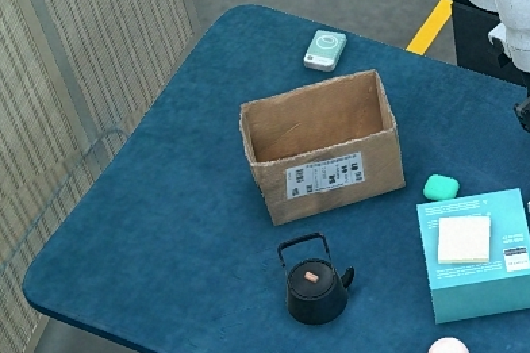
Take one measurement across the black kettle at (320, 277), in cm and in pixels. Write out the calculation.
Actual span ≈ 10.5 cm
Edge pixels: (286, 284), (354, 272)
Apparent span = sqrt((354 - 286)^2 + (284 - 272)^2) = 69 px
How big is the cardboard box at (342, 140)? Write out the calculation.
Actual span ≈ 24.5 cm
Edge pixels: (250, 167), (396, 125)
Apparent span = sqrt((396 - 250)^2 + (167 - 125)^2) = 152 px
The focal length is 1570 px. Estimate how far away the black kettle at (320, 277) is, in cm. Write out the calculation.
Distance = focal length * actual span / apparent span = 1570 * 10.5 / 69 = 238.9 cm
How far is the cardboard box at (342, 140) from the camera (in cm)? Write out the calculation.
Distance = focal length * actual span / apparent span = 1570 * 24.5 / 152 = 253.1 cm
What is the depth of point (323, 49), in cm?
274.0
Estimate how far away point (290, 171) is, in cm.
244.7
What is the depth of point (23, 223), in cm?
315.6
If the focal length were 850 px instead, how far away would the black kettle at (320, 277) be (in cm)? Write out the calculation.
Distance = focal length * actual span / apparent span = 850 * 10.5 / 69 = 129.3 cm
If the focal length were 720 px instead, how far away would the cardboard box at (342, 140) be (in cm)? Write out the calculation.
Distance = focal length * actual span / apparent span = 720 * 24.5 / 152 = 116.1 cm
